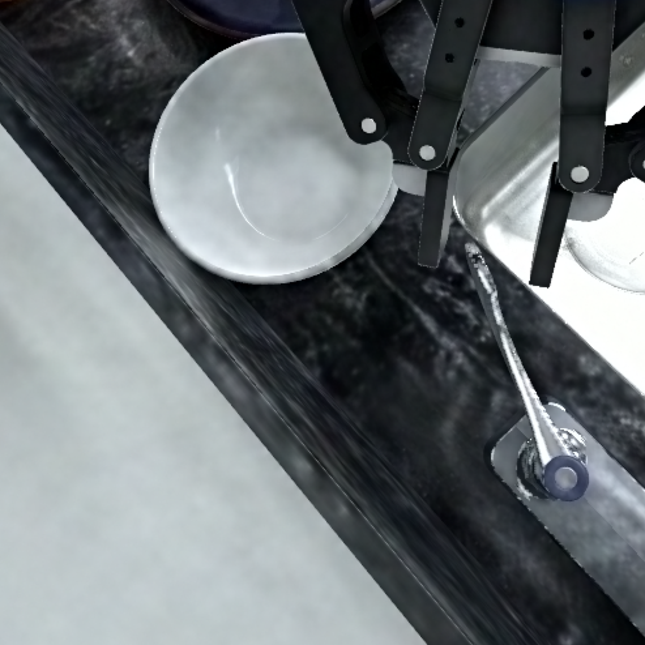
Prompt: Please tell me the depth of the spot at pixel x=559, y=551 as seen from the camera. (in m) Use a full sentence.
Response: The photo places the spot at pixel x=559, y=551 at a depth of 0.288 m.

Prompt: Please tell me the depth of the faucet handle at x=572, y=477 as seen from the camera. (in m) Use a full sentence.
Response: The photo places the faucet handle at x=572, y=477 at a depth of 0.230 m.

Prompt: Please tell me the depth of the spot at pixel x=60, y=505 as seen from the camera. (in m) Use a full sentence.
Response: The photo places the spot at pixel x=60, y=505 at a depth of 0.121 m.

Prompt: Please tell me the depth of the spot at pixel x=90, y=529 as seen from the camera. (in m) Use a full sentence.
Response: The photo places the spot at pixel x=90, y=529 at a depth of 0.123 m.

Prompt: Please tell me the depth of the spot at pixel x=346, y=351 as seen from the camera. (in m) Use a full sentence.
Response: The photo places the spot at pixel x=346, y=351 at a depth of 0.328 m.

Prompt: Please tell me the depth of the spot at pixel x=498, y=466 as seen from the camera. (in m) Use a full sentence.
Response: The photo places the spot at pixel x=498, y=466 at a depth of 0.284 m.

